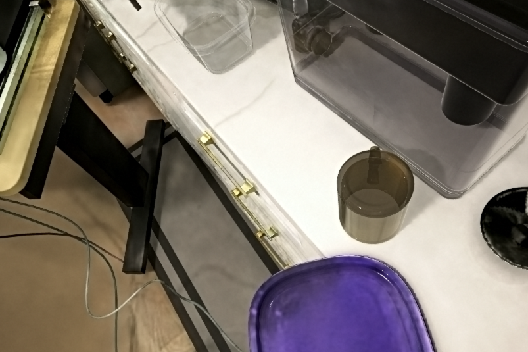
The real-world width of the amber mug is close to 68 millimeters.
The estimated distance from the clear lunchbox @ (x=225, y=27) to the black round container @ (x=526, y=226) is 482 millimeters.
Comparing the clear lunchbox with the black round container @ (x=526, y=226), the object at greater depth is the clear lunchbox.
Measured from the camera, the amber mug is 387 millimeters away.
